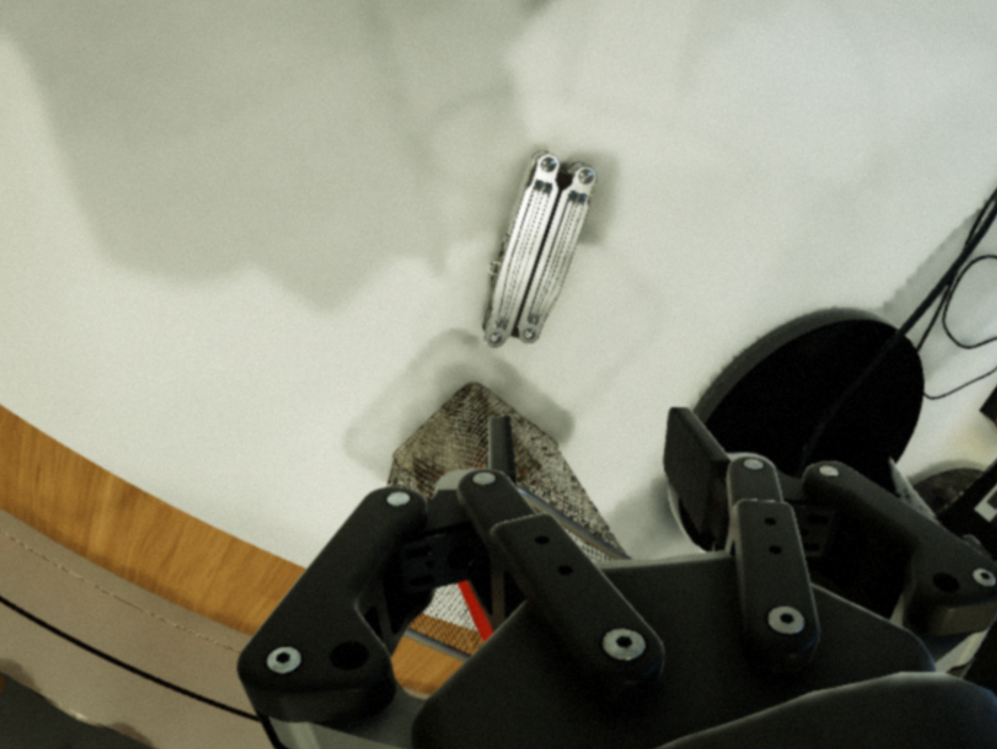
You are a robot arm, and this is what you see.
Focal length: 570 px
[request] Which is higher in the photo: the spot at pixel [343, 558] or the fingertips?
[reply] The fingertips
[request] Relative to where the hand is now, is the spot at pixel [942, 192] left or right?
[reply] Right
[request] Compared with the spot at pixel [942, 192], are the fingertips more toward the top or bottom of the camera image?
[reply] Bottom
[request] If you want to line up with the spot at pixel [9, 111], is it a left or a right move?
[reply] Left
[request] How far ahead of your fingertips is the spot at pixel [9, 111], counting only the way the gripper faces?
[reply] 89 mm
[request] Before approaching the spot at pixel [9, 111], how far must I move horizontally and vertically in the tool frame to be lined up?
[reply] Left 287 mm and up 142 mm
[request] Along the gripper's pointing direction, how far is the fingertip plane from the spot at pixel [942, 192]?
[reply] 137 mm
